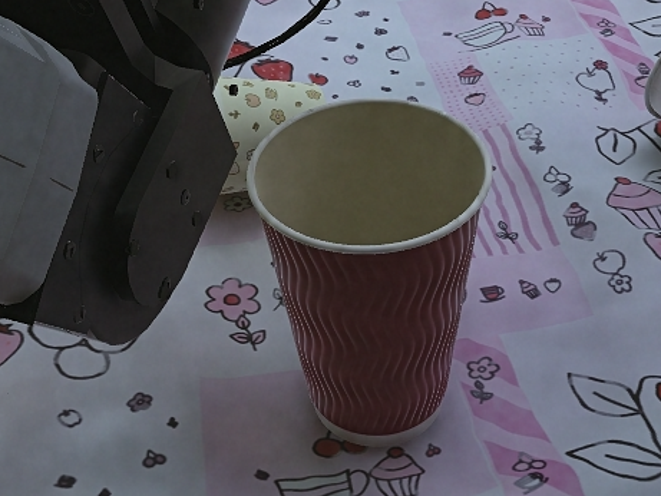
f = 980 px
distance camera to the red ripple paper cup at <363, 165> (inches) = 15.9
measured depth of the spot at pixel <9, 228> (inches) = 7.4
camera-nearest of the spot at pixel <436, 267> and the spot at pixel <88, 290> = spot at pixel <88, 290>
